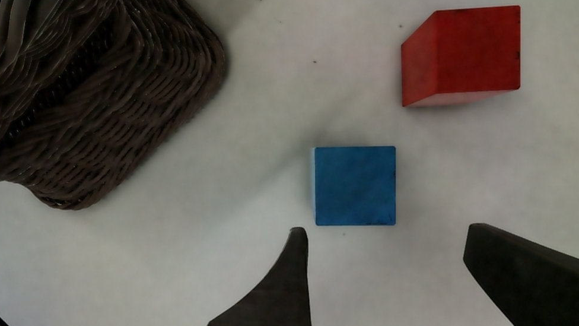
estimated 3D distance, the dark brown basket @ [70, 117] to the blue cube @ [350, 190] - 0.169 m
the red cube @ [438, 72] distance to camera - 0.152 m
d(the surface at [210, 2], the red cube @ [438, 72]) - 0.177 m
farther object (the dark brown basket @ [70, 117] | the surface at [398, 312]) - the surface at [398, 312]
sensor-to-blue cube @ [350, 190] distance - 0.156 m
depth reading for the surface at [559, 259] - 0.082 m
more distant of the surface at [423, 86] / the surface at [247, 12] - the surface at [247, 12]
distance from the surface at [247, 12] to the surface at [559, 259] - 0.228 m
